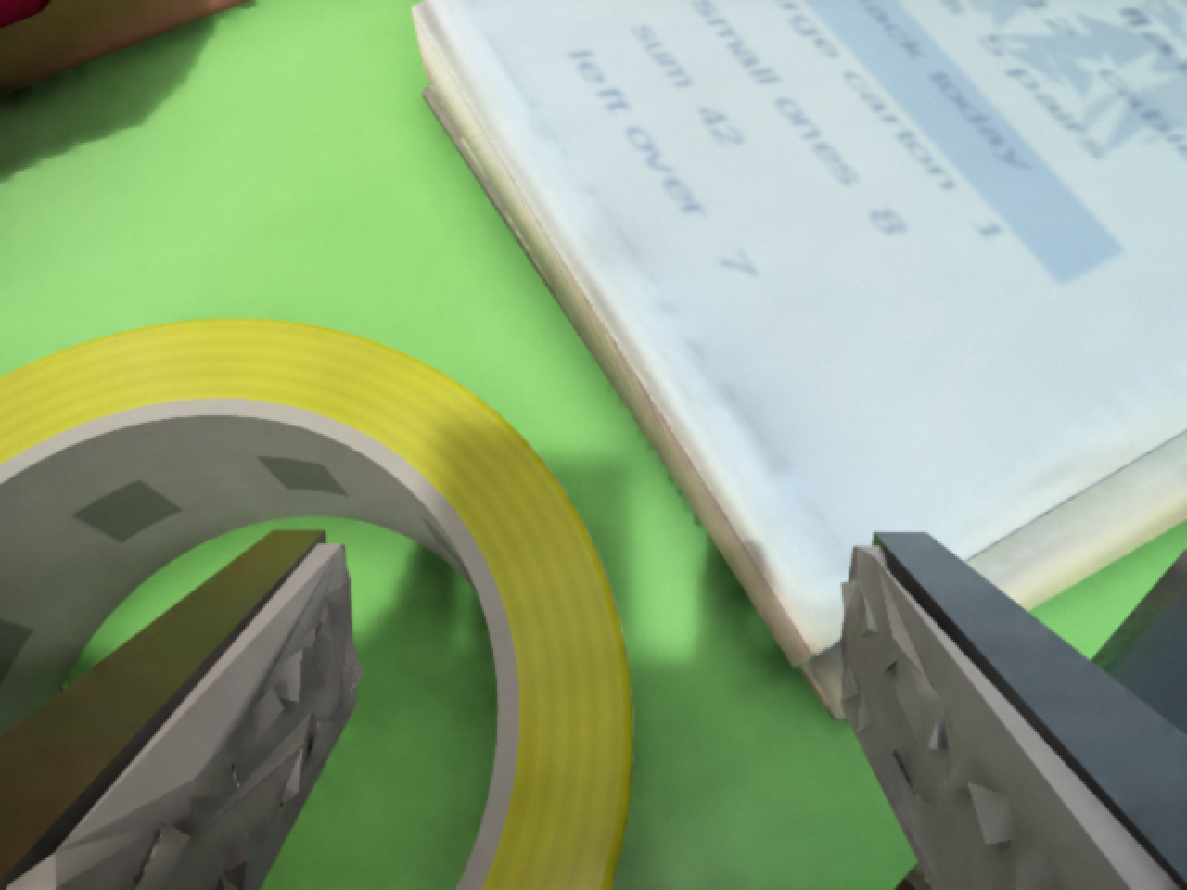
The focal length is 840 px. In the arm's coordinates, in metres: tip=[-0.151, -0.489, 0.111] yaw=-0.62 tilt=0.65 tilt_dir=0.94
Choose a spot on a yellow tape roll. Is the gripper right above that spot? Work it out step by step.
Yellow tape roll: pixel (366, 418)
Spot straight below the gripper: (597, 672)
Gap right in the image ≈ -0.031 m
Gap up in the image ≈ 0.033 m
Image right, in the arm's axes = (cos(yaw), sin(yaw)) = (cos(-0.62), sin(-0.62)) = (0.814, -0.581)
Image up, in the arm's axes = (-sin(yaw), cos(yaw)) = (0.581, 0.814)
Move = gap right * image right + gap up * image up = -0.031 * (0.814, -0.581) + 0.033 * (0.581, 0.814) = (-0.006, 0.045) m
New position = tip + move = (-0.151, -0.489) + (-0.006, 0.045) = (-0.157, -0.444) m
Length of the move = sqrt((-0.006)^2 + 0.045^2) = 0.045 m
Lined up (within 0.02 m)? 0.045 >= 0.02, so no
